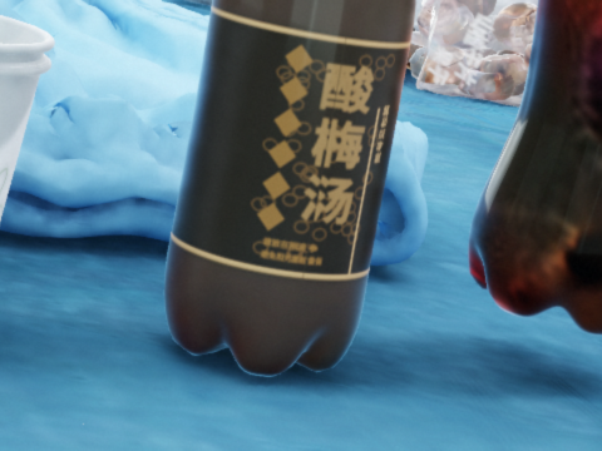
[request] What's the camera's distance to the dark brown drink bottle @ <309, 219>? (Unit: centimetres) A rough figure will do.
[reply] 63
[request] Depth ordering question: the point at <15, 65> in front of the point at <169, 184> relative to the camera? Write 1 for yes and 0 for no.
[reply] 1
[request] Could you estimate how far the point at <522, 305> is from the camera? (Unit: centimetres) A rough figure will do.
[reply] 69
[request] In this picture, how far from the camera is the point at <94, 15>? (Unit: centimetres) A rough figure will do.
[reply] 119
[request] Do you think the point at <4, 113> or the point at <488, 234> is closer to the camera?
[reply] point at <4, 113>
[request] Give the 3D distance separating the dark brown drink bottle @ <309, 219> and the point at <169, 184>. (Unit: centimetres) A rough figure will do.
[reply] 14
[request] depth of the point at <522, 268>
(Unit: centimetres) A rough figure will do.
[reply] 68
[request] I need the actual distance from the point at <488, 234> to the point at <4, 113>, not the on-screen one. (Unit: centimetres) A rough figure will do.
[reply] 17
